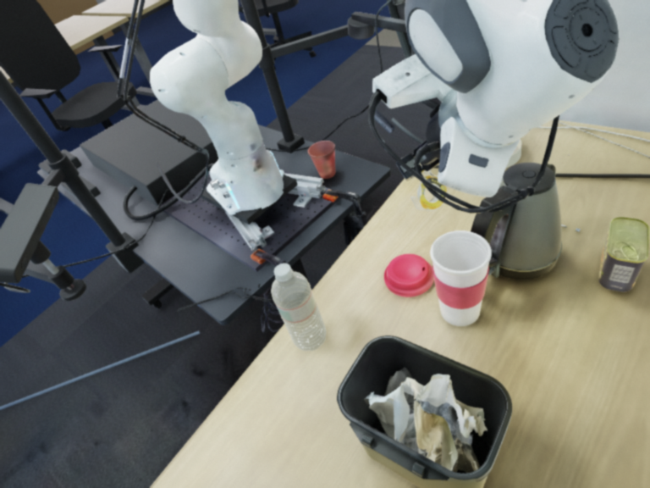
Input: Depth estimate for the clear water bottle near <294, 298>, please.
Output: 69.1 centimeters
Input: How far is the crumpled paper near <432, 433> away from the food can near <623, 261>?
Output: 43.5 centimeters
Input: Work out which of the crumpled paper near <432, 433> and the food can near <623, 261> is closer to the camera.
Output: the crumpled paper
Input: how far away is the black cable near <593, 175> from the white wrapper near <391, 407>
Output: 71.3 centimeters
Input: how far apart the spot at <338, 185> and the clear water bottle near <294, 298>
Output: 57.0 centimeters
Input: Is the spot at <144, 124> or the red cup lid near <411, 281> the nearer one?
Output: the red cup lid near <411, 281>
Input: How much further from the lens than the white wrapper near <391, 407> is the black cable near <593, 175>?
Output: 37.7 centimeters
